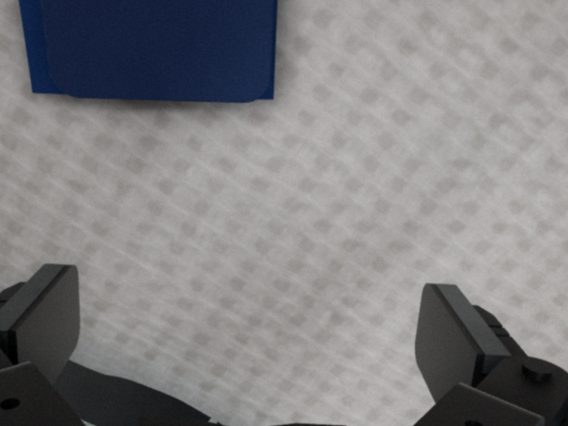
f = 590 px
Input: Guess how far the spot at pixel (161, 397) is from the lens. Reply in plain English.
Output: It's roughly 0.936 m from the lens.
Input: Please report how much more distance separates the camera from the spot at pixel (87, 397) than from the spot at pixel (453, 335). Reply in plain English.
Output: I'd say 0.809 m.
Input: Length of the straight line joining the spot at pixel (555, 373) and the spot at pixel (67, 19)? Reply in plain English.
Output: They're about 0.133 m apart.
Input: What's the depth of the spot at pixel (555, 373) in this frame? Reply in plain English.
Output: Roughly 0.104 m.
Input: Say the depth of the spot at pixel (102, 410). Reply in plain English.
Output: About 0.944 m.
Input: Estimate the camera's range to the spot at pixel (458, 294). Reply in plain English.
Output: I'd estimate 0.137 m.
